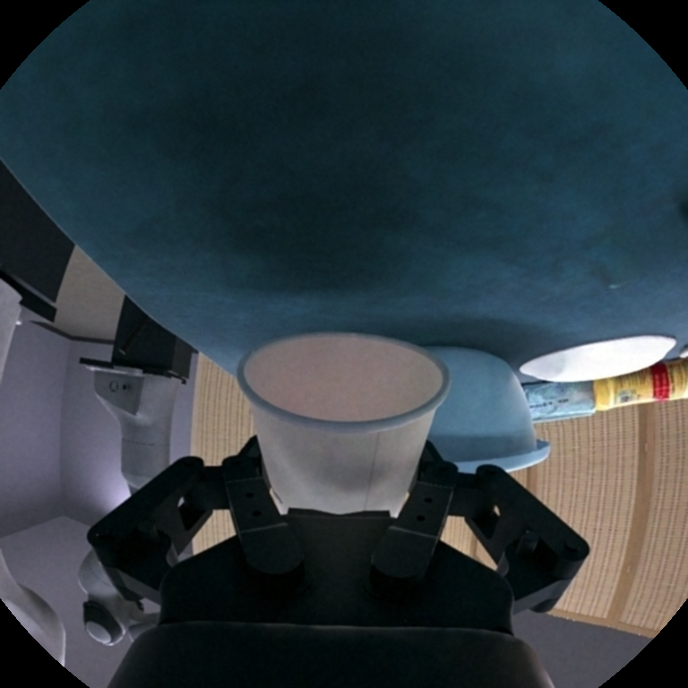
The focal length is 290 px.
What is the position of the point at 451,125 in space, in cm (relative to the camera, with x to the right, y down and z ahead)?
(2.3, -4.7, 4.8)

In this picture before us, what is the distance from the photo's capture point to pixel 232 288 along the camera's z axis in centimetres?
13.5

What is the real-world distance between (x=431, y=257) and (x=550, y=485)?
4.023 feet

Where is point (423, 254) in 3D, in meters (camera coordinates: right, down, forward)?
(0.029, -0.033, 0.102)

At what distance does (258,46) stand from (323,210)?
0.05m

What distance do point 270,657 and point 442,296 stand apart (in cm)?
14.2

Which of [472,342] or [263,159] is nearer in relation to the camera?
[263,159]

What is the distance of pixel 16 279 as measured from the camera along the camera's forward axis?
0.346 ft

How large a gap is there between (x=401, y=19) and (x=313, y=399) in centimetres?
14.1

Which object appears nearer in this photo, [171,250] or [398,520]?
[398,520]

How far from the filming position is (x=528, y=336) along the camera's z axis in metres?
0.19

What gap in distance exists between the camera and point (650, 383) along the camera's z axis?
10.51 inches

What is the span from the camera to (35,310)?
5.25 inches

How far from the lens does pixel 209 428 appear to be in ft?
4.40

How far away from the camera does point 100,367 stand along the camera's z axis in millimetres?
436

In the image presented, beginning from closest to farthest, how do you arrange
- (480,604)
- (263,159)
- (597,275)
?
(480,604) < (263,159) < (597,275)

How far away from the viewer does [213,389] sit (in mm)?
1392

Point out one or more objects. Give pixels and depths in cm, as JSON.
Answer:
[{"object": "white round disc", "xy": [603, 363], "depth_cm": 20.5}, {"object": "white paper cup", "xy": [333, 413], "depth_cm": 14.4}]
